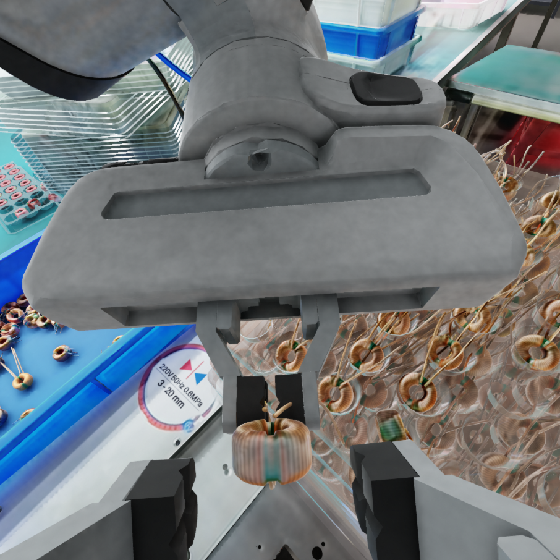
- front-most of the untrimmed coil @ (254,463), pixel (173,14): The untrimmed coil @ (254,463).
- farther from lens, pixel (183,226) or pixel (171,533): Pixel (183,226).
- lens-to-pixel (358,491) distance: 7.8 cm.
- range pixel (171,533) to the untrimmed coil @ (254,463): 2.2 cm.
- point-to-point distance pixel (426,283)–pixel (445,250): 1.5 cm.
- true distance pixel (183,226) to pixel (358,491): 11.0 cm.
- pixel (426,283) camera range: 12.2 cm.
